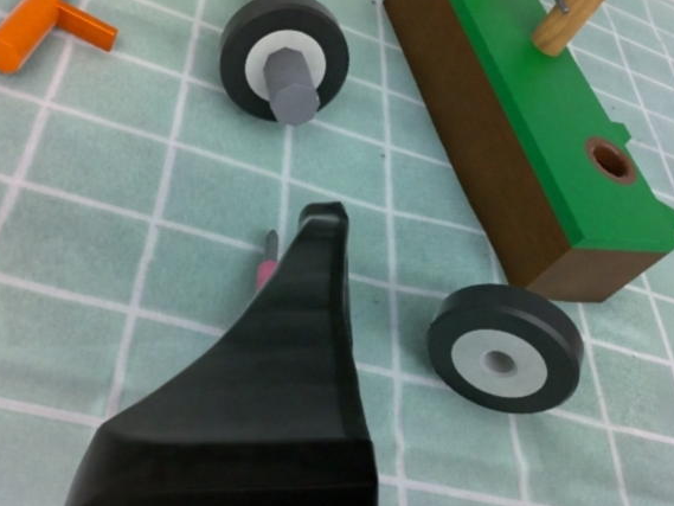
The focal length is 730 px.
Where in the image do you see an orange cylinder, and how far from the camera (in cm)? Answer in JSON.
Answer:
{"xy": [21, 21], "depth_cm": 25.9}

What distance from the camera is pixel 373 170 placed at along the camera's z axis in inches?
12.69

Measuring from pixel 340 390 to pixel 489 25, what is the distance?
0.308 meters

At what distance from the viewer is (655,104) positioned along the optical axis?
1.571ft

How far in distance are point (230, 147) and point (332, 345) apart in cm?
23.1

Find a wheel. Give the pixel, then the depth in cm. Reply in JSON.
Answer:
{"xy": [489, 346], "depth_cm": 24.5}

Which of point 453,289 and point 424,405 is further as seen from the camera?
point 453,289

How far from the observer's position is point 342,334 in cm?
7.2

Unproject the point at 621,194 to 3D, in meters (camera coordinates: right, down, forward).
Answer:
(0.116, -0.024, 0.302)

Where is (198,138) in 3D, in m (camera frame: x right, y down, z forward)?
(-0.055, -0.046, 0.287)

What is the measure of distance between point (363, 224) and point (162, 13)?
130 millimetres

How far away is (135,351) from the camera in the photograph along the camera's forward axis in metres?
0.223

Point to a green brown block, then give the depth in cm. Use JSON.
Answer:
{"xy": [459, 57], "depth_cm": 34.3}

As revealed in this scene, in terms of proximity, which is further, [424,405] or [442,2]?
[442,2]

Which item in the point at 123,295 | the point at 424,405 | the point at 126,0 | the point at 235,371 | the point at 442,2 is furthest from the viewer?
the point at 442,2

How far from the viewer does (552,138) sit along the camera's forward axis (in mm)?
304

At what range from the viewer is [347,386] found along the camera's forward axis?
62mm

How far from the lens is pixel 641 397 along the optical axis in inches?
12.21

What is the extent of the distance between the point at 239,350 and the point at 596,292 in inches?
11.03

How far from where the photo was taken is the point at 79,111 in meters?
0.268
